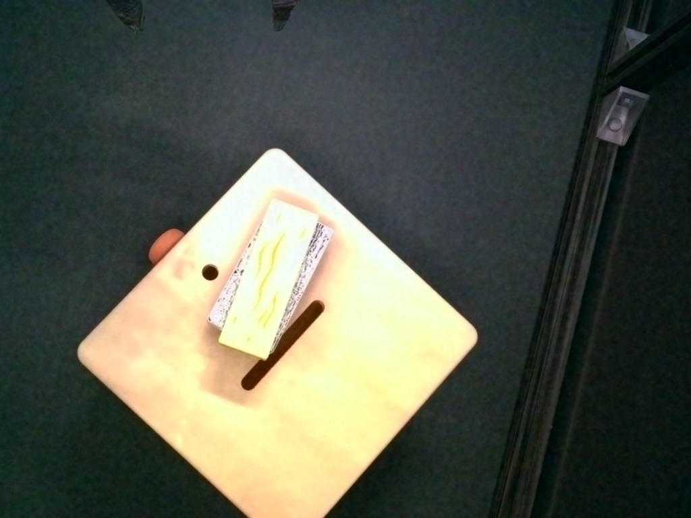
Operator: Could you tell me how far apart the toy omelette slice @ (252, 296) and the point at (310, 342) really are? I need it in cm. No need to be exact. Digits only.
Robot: 5
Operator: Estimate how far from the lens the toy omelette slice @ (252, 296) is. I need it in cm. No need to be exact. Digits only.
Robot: 52
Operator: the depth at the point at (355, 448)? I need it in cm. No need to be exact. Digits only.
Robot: 55
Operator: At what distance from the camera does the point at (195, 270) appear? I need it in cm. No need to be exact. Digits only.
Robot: 55
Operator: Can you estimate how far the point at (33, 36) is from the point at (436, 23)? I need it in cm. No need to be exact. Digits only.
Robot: 26
